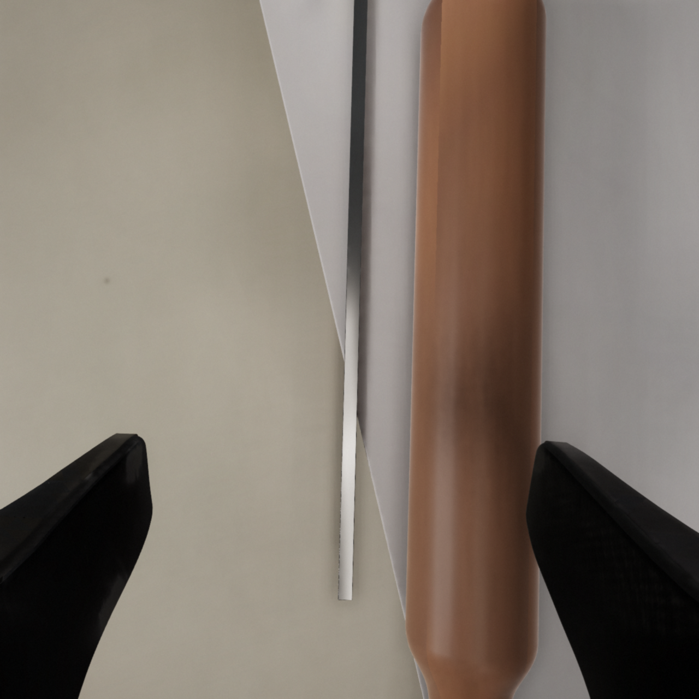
Teleop question: on the wrist feed, do I drive up or down to aim at the point at column 72, row 19? Return JSON.
=> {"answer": "up"}
Move the jaws to point at the point at column 134, row 262: how far each way (centimeters)? Round it. Return JSON. Count right and down as positive.
=> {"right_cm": -8, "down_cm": -1}
The wooden rolling pin located at column 491, row 468 sits on which side of the fingers, left or right? Return JSON.
=> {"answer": "right"}
Where does the point at column 72, row 19 sit, left or right, with respect to the gripper? Return JSON.
=> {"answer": "left"}
How far ahead, along the approach direction, is the wooden rolling pin located at column 491, row 468 from the gripper fingers (centimeters)? Round it. Return JSON.
=> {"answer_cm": 3}
What is the remaining forward travel for the fingers to reach the skewer located at column 352, row 282 (centimeters)? Round it. Return JSON.
=> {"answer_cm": 10}
